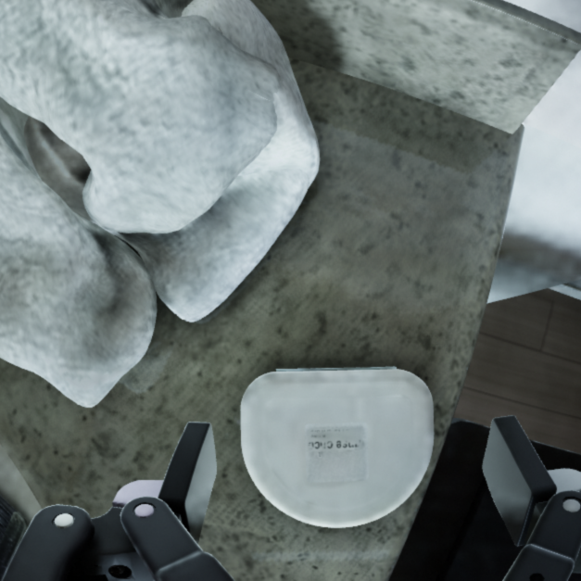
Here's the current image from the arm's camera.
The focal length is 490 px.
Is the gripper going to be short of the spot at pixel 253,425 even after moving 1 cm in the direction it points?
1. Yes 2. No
1

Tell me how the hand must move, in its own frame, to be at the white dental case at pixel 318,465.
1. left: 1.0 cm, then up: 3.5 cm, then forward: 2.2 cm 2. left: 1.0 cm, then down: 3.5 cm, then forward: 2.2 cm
2

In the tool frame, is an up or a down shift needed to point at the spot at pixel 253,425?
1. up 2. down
2

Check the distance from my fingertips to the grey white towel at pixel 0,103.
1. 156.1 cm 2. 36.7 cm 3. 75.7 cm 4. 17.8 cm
4

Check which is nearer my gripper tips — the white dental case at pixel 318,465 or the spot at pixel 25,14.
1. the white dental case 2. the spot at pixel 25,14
1

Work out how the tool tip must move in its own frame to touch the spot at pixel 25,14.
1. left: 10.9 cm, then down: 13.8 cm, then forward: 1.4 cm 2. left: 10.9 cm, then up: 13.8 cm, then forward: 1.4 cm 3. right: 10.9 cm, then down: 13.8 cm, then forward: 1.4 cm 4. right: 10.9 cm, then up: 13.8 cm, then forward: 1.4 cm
2

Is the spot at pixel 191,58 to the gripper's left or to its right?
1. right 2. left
2

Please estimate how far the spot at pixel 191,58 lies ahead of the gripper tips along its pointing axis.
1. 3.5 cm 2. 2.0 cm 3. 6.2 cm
2

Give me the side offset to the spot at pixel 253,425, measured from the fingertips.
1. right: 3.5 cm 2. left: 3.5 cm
2

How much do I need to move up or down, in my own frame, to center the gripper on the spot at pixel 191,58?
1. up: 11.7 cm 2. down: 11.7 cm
1

